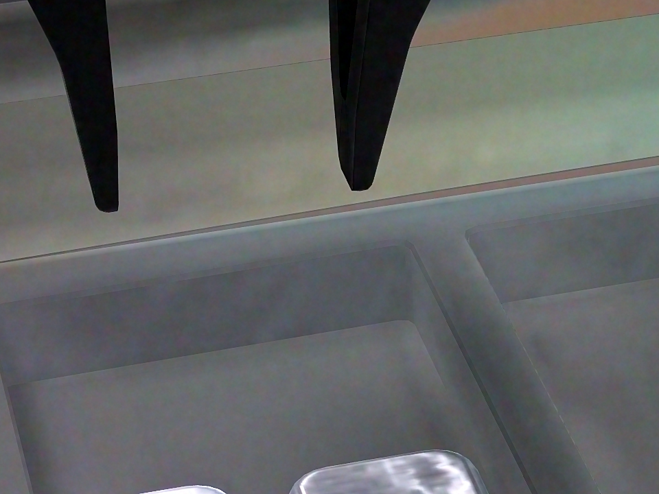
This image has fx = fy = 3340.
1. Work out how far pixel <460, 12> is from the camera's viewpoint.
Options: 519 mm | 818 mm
818 mm
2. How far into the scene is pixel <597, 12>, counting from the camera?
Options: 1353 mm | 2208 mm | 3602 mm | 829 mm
829 mm
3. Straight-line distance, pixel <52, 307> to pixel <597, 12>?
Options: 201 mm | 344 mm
201 mm
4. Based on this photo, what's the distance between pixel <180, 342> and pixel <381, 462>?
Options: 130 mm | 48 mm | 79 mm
79 mm
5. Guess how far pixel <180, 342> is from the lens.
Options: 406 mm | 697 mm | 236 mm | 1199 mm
697 mm
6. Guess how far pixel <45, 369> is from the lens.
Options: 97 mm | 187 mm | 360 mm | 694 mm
694 mm
